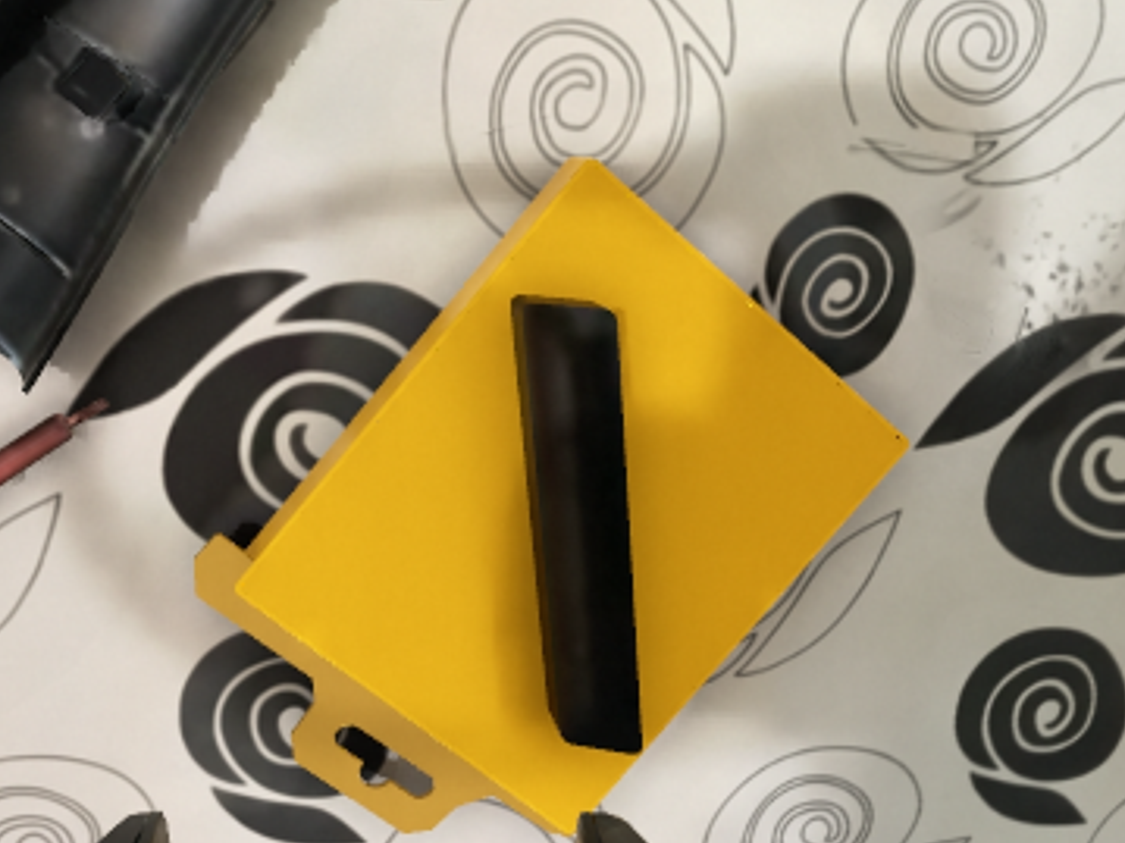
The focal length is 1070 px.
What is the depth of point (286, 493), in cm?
24.6
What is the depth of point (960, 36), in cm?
23.8
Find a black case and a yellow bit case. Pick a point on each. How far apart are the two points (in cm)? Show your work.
Black case: at (590, 502), depth ≈ 22.8 cm
Yellow bit case: at (712, 408), depth ≈ 23.8 cm
Gap in the image plane ≈ 3.5 cm
Depth gap = 23.8 - 22.8 = 1.0 cm
Straight-line distance = sqrt(gap in the image plane^2 + depth gap^2) = sqrt(3.5^2 + 1.0^2) = 3.6 cm
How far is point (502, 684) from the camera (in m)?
0.249
